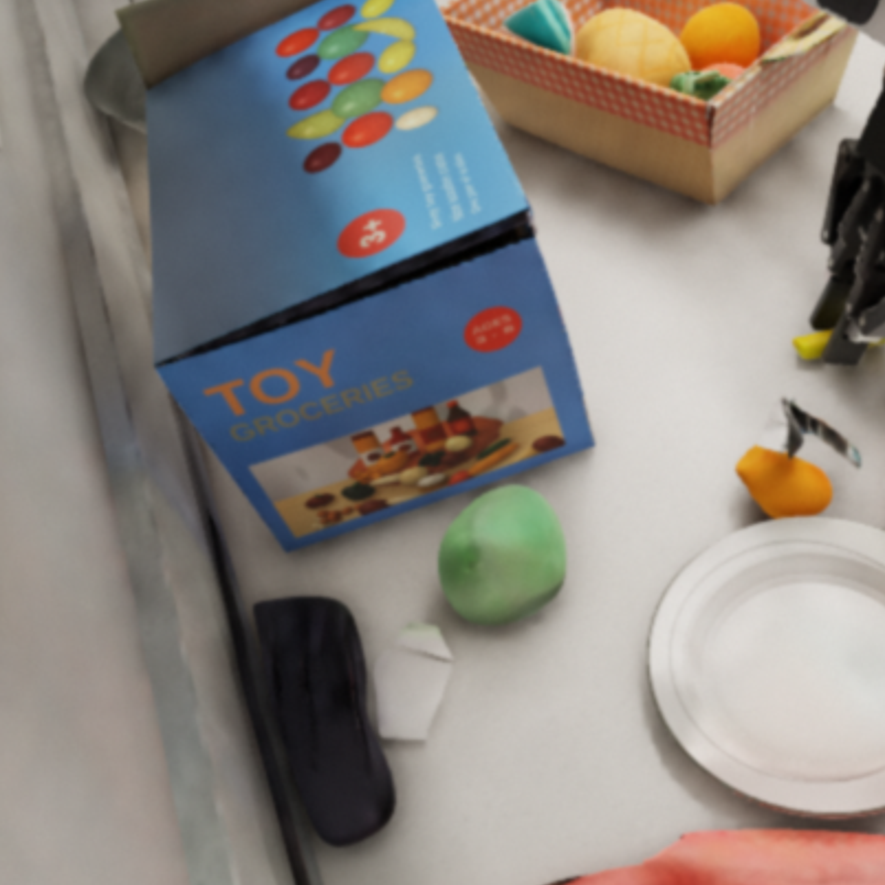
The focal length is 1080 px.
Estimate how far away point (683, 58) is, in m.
0.745
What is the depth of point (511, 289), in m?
0.541
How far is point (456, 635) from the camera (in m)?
0.587
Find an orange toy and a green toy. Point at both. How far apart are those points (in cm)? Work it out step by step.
Orange toy: at (784, 487), depth ≈ 55.2 cm
Green toy: at (516, 529), depth ≈ 54.5 cm
Difference in the image plane ≈ 13.9 cm
Depth difference = 55.2 − 54.5 = 0.7 cm
Straight-line distance = √(difference in the image plane² + depth difference²) = √(13.9² + 0.7²) = 13.9 cm
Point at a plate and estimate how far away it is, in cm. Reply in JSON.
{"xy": [853, 679], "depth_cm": 51.7}
